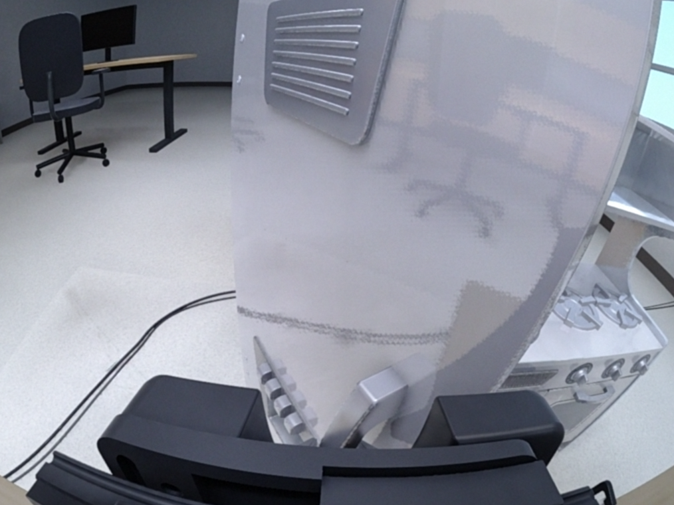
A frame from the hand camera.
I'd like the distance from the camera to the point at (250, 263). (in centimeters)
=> approx. 25.7 centimeters
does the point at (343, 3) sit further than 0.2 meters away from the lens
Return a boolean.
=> false
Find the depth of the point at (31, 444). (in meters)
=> approx. 0.505 meters
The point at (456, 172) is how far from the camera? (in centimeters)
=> approx. 8.1 centimeters
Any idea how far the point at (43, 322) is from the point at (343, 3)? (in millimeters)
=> approx. 1286 millimeters
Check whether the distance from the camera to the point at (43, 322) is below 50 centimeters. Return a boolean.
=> false
